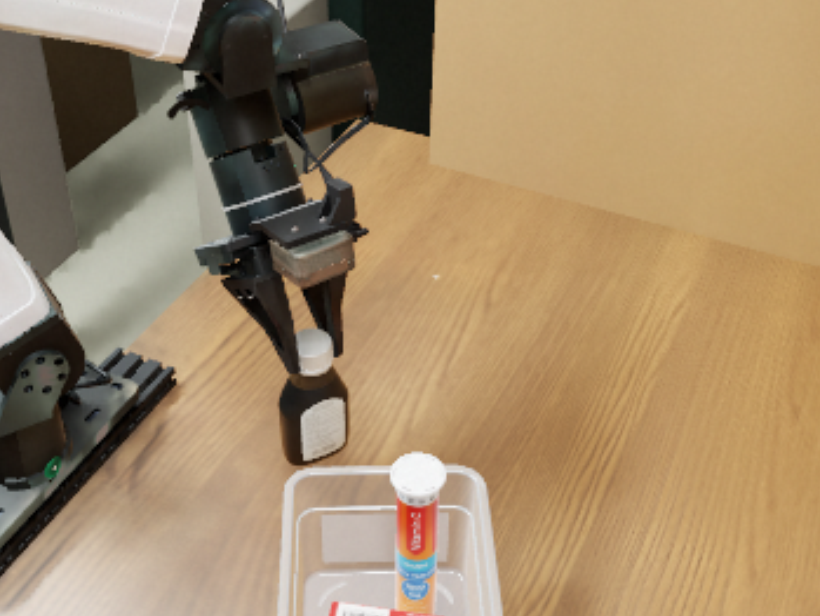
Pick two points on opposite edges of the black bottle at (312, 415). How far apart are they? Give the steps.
Physical span ~ 5.2 cm
Opposite edges: (279, 418), (349, 412)
Span in pixels = sqrt((349 - 279)**2 + (418 - 412)**2) = 70 px
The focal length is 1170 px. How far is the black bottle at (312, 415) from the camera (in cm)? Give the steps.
Distance = focal length * physical span / span in pixels = 1170 * 5.2 / 70 = 86.9 cm
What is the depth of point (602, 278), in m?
1.118
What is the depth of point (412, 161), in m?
1.288
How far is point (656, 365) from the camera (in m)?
1.018
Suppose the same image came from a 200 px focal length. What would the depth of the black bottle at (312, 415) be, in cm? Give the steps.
Distance = focal length * physical span / span in pixels = 200 * 5.2 / 70 = 14.9 cm
